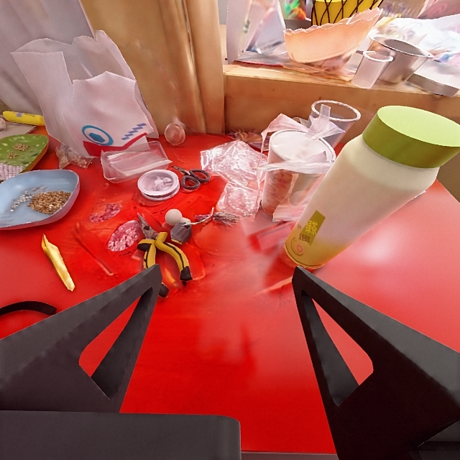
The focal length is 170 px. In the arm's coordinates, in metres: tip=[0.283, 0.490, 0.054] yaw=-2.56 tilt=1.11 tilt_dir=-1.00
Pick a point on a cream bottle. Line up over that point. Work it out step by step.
Cream bottle: pixel (399, 165)
Going straight down, the gripper lands at: (223, 307)
Gap right in the image: about 0.121 m
Gap up in the image: about 0.071 m
Image right, in the arm's axes = (cos(yaw), sin(yaw)) = (cos(-2.56), sin(-2.56)) = (-0.836, -0.549)
Image up, in the arm's axes = (-sin(yaw), cos(yaw)) = (0.549, -0.836)
Move = gap right * image right + gap up * image up = 0.121 * (-0.836, -0.549) + 0.071 * (0.549, -0.836) = (-0.062, -0.126) m
Target = tip + move = (0.283, 0.490) + (-0.062, -0.126) = (0.221, 0.364) m
Distance to move = sqrt((-0.062)^2 + (-0.126)^2) = 0.140 m
Already lined up (within 0.02 m)? 0.140 >= 0.02, so no
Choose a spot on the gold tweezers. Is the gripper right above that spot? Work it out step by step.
Gold tweezers: pixel (53, 256)
Going straight down, the gripper lands at: (223, 307)
Gap right in the image: about -0.260 m
Gap up in the image: about 0.063 m
Image right, in the arm's axes = (cos(yaw), sin(yaw)) = (cos(-2.56), sin(-2.56)) = (-0.836, -0.549)
Image up, in the arm's axes = (-sin(yaw), cos(yaw)) = (0.549, -0.836)
Move = gap right * image right + gap up * image up = -0.260 * (-0.836, -0.549) + 0.063 * (0.549, -0.836) = (0.252, 0.090) m
Target = tip + move = (0.283, 0.490) + (0.252, 0.090) = (0.535, 0.580) m
Distance to move = sqrt(0.252^2 + 0.090^2) = 0.268 m
Lined up (within 0.02 m)? 0.268 >= 0.02, so no
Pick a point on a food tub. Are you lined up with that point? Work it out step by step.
Food tub: pixel (284, 182)
Going straight down, the gripper lands at: (223, 307)
Gap right in the image: about 0.079 m
Gap up in the image: about 0.155 m
Image right, in the arm's axes = (cos(yaw), sin(yaw)) = (cos(-2.56), sin(-2.56)) = (-0.836, -0.549)
Image up, in the arm's axes = (-sin(yaw), cos(yaw)) = (0.549, -0.836)
Move = gap right * image right + gap up * image up = 0.079 * (-0.836, -0.549) + 0.155 * (0.549, -0.836) = (0.019, -0.173) m
Target = tip + move = (0.283, 0.490) + (0.019, -0.173) = (0.302, 0.317) m
Distance to move = sqrt(0.019^2 + (-0.173)^2) = 0.174 m
Lined up (within 0.02 m)? 0.174 >= 0.02, so no
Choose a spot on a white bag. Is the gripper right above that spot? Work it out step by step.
White bag: pixel (87, 110)
Going straight down, the gripper lands at: (223, 307)
Gap right in the image: about -0.247 m
Gap up in the image: about 0.285 m
Image right, in the arm's axes = (cos(yaw), sin(yaw)) = (cos(-2.56), sin(-2.56)) = (-0.836, -0.549)
Image up, in the arm's axes = (-sin(yaw), cos(yaw)) = (0.549, -0.836)
Move = gap right * image right + gap up * image up = -0.247 * (-0.836, -0.549) + 0.285 * (0.549, -0.836) = (0.363, -0.103) m
Target = tip + move = (0.283, 0.490) + (0.363, -0.103) = (0.646, 0.387) m
Distance to move = sqrt(0.363^2 + (-0.103)^2) = 0.377 m
Lined up (within 0.02 m)? 0.377 >= 0.02, so no
